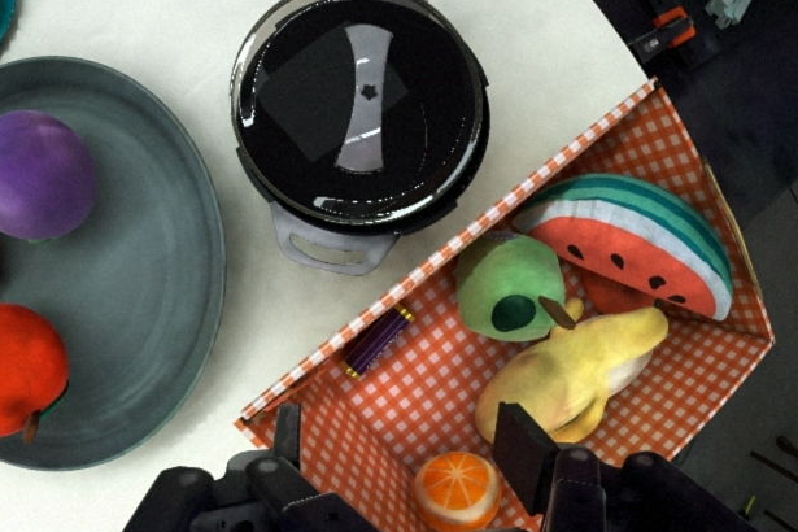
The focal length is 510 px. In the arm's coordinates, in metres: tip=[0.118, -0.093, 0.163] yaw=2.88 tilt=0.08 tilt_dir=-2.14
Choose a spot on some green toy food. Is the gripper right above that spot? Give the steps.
Green toy food: pixel (518, 296)
Going straight down, the gripper lands at: (352, 337)
Offset right in the picture ~ 0.067 m
Offset up in the picture ~ 0.037 m
Picture right, in the arm's axes = (cos(yaw), sin(yaw)) = (cos(2.88), sin(2.88)) = (-0.966, 0.259)
Picture up, in the arm's axes = (-sin(yaw), cos(yaw)) = (-0.259, -0.966)
Move = offset right * picture right + offset up * picture up = 0.067 * (-0.966, 0.259) + 0.037 * (-0.259, -0.966) = (-0.074, -0.018) m
Target = tip + move = (0.118, -0.093) + (-0.074, -0.018) = (0.044, -0.111) m
Distance to move = sqrt((-0.074)**2 + (-0.018)**2) = 0.076 m
Lined up (within 0.02 m)? 0.076 >= 0.02, so no
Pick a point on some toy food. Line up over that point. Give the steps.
Toy food: pixel (627, 241)
Going straight down, the gripper lands at: (352, 337)
Offset right in the picture ~ 0.132 m
Offset up in the picture ~ 0.066 m
Picture right, in the arm's axes = (cos(yaw), sin(yaw)) = (cos(2.88), sin(2.88)) = (-0.966, 0.259)
Picture up, in the arm's axes = (-sin(yaw), cos(yaw)) = (-0.259, -0.966)
Move = offset right * picture right + offset up * picture up = 0.132 * (-0.966, 0.259) + 0.066 * (-0.259, -0.966) = (-0.145, -0.030) m
Target = tip + move = (0.118, -0.093) + (-0.145, -0.030) = (-0.027, -0.123) m
Distance to move = sqrt((-0.145)**2 + (-0.030)**2) = 0.148 m
Lined up to begin with (within 0.02 m)? 0.148 >= 0.02, so no
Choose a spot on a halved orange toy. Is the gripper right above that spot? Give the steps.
Halved orange toy: pixel (470, 491)
Going straight down, the gripper lands at: (352, 337)
Offset right in the picture ~ 0.064 m
Offset up in the picture ~ -0.078 m
Picture right, in the arm's axes = (cos(yaw), sin(yaw)) = (cos(2.88), sin(2.88)) = (-0.966, 0.259)
Picture up, in the arm's axes = (-sin(yaw), cos(yaw)) = (-0.259, -0.966)
Move = offset right * picture right + offset up * picture up = 0.064 * (-0.966, 0.259) + (-0.078) * (-0.259, -0.966) = (-0.042, 0.092) m
Target = tip + move = (0.118, -0.093) + (-0.042, 0.092) = (0.076, -0.001) m
Distance to move = sqrt((-0.042)**2 + 0.092**2) = 0.101 m
Lined up (within 0.02 m)? 0.101 >= 0.02, so no
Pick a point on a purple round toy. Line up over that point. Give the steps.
Purple round toy: pixel (31, 156)
Going straight down, the gripper lands at: (352, 337)
Offset right in the picture ~ -0.159 m
Offset up in the picture ~ 0.102 m
Picture right, in the arm's axes = (cos(yaw), sin(yaw)) = (cos(2.88), sin(2.88)) = (-0.966, 0.259)
Picture up, in the arm's axes = (-sin(yaw), cos(yaw)) = (-0.259, -0.966)
Move = offset right * picture right + offset up * picture up = -0.159 * (-0.966, 0.259) + 0.102 * (-0.259, -0.966) = (0.127, -0.140) m
Target = tip + move = (0.118, -0.093) + (0.127, -0.140) = (0.245, -0.233) m
Distance to move = sqrt(0.127**2 + (-0.140)**2) = 0.189 m
Lined up to begin with (within 0.02 m)? 0.189 >= 0.02, so no
